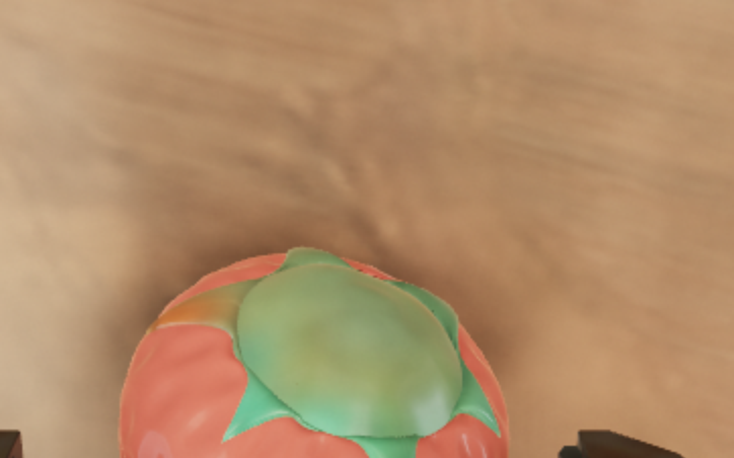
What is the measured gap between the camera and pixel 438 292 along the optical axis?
15.4cm

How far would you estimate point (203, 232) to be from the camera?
0.151m

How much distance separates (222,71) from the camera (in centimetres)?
14.5

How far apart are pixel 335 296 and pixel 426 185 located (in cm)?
2.8

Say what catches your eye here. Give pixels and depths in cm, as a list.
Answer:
- red strawberry toy [335, 371]: 12.2 cm

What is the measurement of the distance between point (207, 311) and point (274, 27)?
1.34 inches

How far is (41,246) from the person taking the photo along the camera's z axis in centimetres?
15.1

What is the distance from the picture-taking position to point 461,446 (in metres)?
0.126

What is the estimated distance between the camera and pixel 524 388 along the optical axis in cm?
15.8

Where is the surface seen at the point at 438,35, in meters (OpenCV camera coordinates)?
(0.008, -0.021, 0.145)

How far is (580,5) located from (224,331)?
5.3 centimetres

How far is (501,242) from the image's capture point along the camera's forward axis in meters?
0.152

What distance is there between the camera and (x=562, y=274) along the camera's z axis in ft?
0.504

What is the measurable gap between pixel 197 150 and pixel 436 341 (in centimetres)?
3.7

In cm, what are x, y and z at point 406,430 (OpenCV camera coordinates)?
(0.4, 1.9, 12.3)
